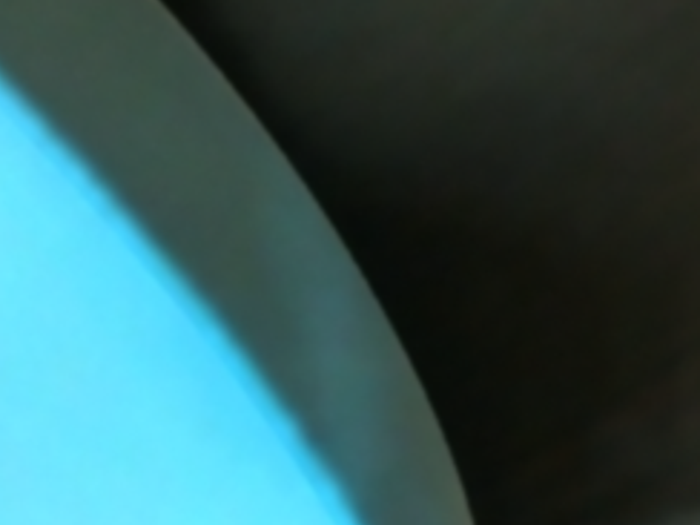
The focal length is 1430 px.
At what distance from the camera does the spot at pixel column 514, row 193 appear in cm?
10.2cm.

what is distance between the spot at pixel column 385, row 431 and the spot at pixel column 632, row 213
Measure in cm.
2.4cm.

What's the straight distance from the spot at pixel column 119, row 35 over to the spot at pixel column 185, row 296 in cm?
1.6cm.

